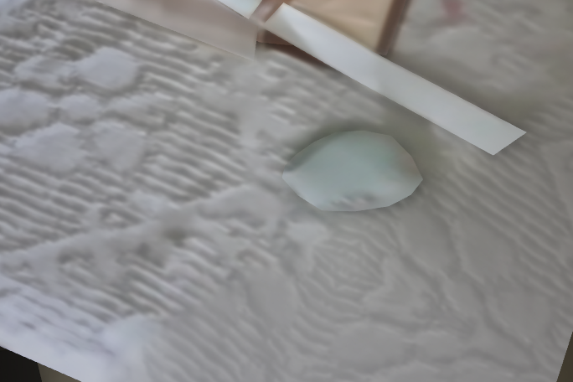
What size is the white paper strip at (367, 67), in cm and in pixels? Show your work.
Actual span ≈ 14.8 cm
Opposite edges: (270, 16), (510, 143)
Span in the image = √((510 - 270)² + (143 - 16)²) = 272 px
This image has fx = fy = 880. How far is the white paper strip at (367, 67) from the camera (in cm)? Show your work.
Distance from the camera = focal length · actual span / span in the image = 880 · 14.8 / 272 = 47.9 cm
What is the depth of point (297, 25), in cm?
48.8
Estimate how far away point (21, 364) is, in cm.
108.1
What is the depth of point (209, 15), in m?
0.491
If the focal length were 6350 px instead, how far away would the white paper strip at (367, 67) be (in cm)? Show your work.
Distance from the camera = focal length · actual span / span in the image = 6350 · 14.8 / 272 = 345.5 cm
